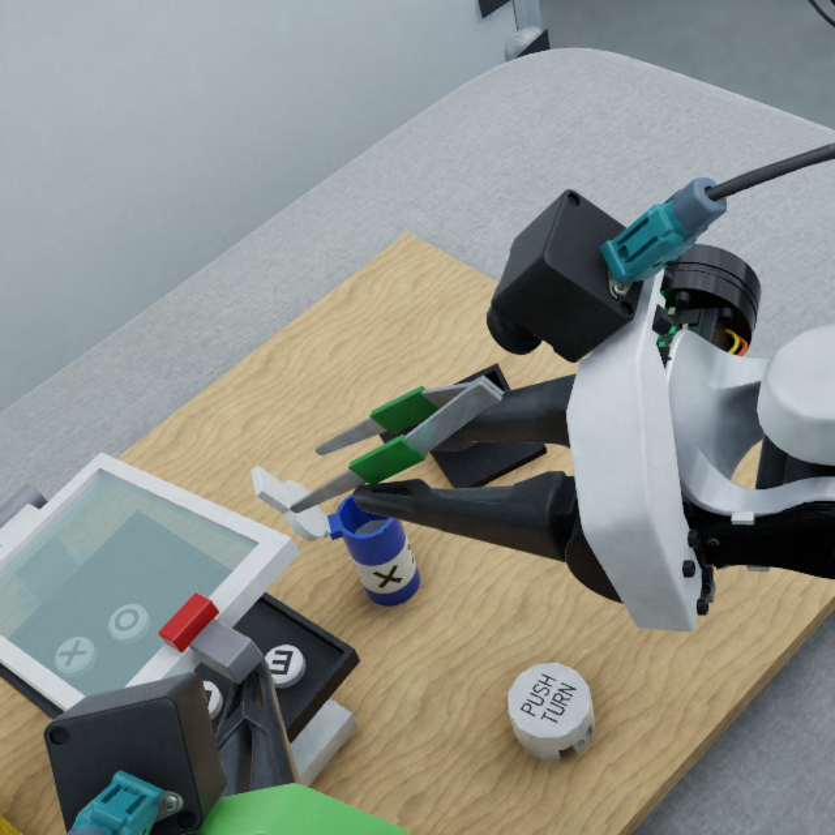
Tell me if the white cap at 553,689 would slide into a 0.02 meters opening without touching the sides. (yes/no)
No.
how far the tweezers at 471,398 from the white cap at 553,689
About 0.160 meters.
Say which is nearer to the lens: the blue pot at 372,553 or the tweezers at 471,398.
The tweezers.
